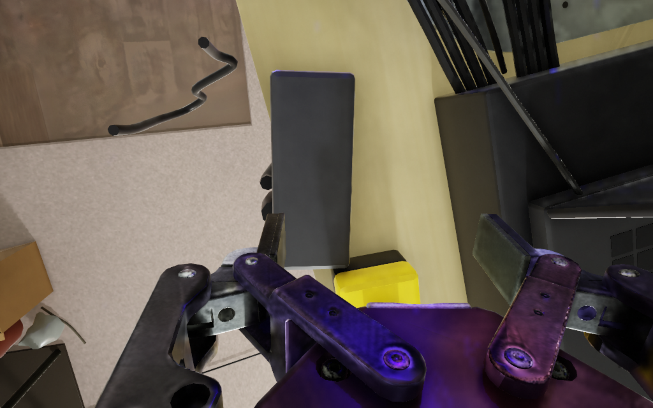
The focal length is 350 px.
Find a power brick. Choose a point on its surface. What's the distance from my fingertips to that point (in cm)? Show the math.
Where the fingertips would meet: at (376, 223), depth ≈ 17.3 cm
Power brick: at (313, 125), depth ≈ 27.1 cm
Forward = object depth - fingertip depth = 27.1 - 17.3 = 9.8 cm
Right of the fingertips ≈ -3.4 cm
Down from the fingertips ≈ -6.9 cm
Straight-line distance = √(forward² + right² + down²) = √(9.8² + (-3.4)² + (-6.9)²) = 12.5 cm
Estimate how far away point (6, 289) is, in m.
1.161
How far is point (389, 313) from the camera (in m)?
0.095
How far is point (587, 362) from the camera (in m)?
0.267
